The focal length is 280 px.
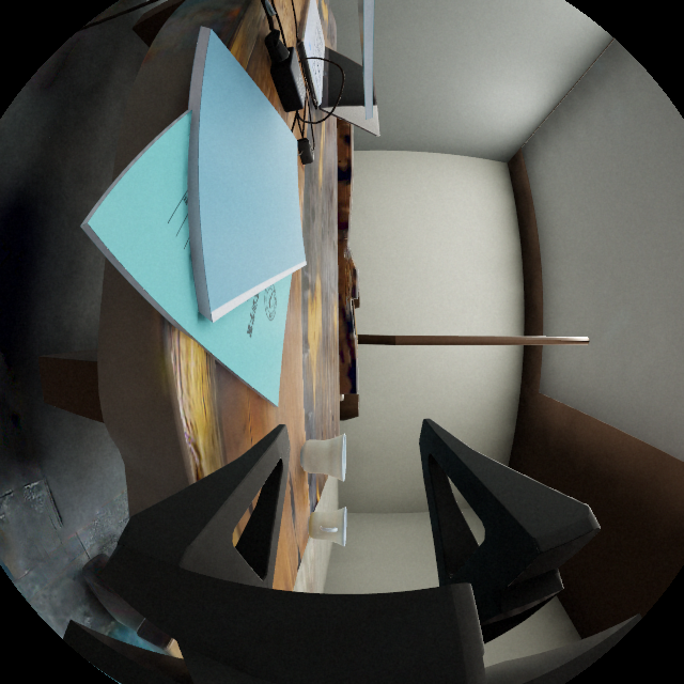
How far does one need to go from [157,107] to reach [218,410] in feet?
0.79

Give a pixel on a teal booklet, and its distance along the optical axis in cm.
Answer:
(127,231), 9.1 cm

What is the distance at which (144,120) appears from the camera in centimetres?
12.9

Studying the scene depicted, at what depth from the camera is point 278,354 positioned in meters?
0.34

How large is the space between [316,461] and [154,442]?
33.8cm

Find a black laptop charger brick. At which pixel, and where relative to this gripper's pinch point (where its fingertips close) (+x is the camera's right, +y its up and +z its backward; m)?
(292,77), offset (-0.069, 0.379, -0.132)

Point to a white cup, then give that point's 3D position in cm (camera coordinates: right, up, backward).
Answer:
(322, 525), at (-3.9, -36.0, -47.1)

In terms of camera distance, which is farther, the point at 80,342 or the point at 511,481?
the point at 80,342

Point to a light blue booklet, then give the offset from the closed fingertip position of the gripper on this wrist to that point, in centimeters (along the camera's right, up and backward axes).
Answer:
(247, 141), offset (-8.5, 20.8, -7.5)

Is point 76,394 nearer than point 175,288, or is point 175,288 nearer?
point 175,288

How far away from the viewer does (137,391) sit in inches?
5.76

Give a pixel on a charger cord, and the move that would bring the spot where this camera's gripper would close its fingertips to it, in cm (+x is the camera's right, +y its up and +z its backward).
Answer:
(305, 156), offset (-7.3, 38.1, -32.8)

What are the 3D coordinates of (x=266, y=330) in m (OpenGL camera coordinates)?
(-0.081, 0.012, -0.296)

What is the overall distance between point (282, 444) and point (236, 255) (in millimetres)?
149

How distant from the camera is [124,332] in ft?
0.48

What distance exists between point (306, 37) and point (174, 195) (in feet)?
1.80

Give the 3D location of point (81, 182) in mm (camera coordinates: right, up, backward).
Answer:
(-756, 464, -468)

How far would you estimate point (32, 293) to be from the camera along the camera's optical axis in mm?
381

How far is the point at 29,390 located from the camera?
37.1cm

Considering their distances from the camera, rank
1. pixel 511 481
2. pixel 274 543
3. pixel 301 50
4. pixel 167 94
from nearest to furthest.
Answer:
pixel 511 481, pixel 274 543, pixel 167 94, pixel 301 50

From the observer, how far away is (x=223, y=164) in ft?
0.51

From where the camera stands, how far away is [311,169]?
55.6 cm
